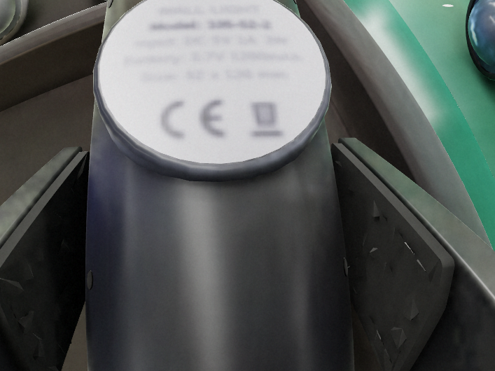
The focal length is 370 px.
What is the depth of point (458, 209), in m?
0.085
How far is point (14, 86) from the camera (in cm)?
14.7
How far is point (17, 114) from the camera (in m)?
0.154
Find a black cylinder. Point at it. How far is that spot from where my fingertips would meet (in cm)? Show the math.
Where the fingertips would meet: pixel (212, 196), depth ≈ 8.0 cm
Black cylinder: pixel (242, 99), depth ≈ 4.9 cm
Ahead = object depth - fingertip depth = 4.9 - 8.0 = -3.1 cm
Right of the fingertips ≈ 0.4 cm
Down from the fingertips ≈ -1.4 cm
Total distance = √(ahead² + right² + down²) = √((-3.1)² + 0.4² + (-1.4)²) = 3.4 cm
